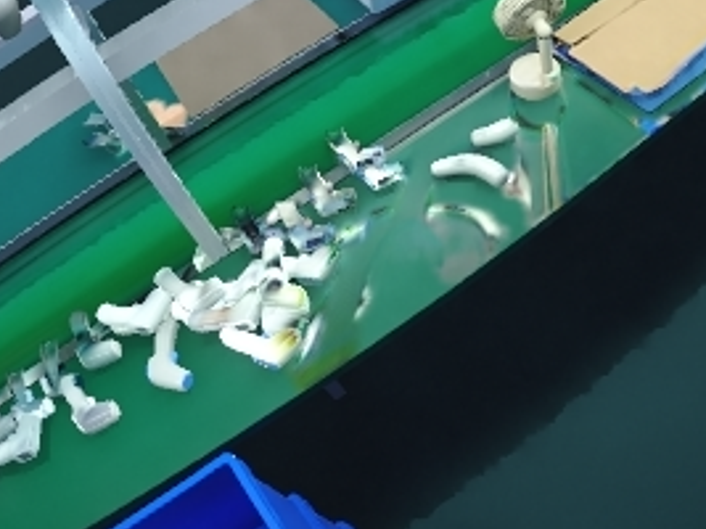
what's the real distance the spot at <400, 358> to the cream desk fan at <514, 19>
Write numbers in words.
One hundred twelve centimetres
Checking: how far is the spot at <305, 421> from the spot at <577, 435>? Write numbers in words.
Seventy-seven centimetres
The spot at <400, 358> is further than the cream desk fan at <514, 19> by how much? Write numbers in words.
Eighty-one centimetres
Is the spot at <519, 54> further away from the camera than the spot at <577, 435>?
No
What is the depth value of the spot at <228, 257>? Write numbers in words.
One hundred forty-six centimetres
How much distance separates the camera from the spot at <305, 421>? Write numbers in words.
Two hundred thirteen centimetres
